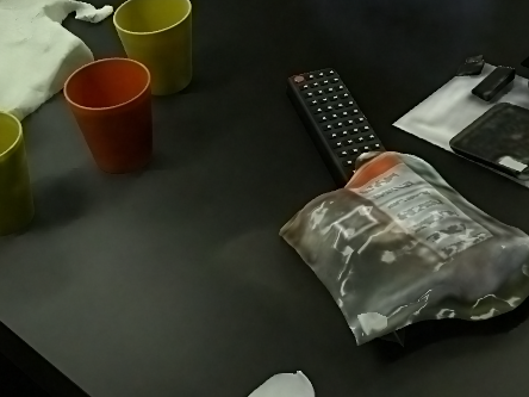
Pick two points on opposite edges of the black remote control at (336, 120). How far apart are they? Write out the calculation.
True size ≈ 5.3 cm
Opposite edges: (309, 136), (359, 108)
Size in pixels = √((359 - 309)² + (136 - 108)²) = 57 px
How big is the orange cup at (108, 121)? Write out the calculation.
True size ≈ 10.6 cm
Opposite edges: (106, 58), (110, 172)
Size in pixels = √((110 - 106)² + (172 - 58)²) = 114 px
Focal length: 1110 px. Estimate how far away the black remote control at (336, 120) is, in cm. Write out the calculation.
Depth = focal length · true size / size in pixels = 1110 · 5.3 / 57 = 103.2 cm
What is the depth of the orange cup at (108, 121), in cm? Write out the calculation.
Depth = focal length · true size / size in pixels = 1110 · 10.6 / 114 = 103.2 cm
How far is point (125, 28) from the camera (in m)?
1.12
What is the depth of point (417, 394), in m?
0.80
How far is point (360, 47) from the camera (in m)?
1.16
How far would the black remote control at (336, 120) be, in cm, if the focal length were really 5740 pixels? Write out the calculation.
Depth = focal length · true size / size in pixels = 5740 · 5.3 / 57 = 533.7 cm
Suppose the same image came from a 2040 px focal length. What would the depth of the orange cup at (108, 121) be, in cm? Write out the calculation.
Depth = focal length · true size / size in pixels = 2040 · 10.6 / 114 = 189.7 cm
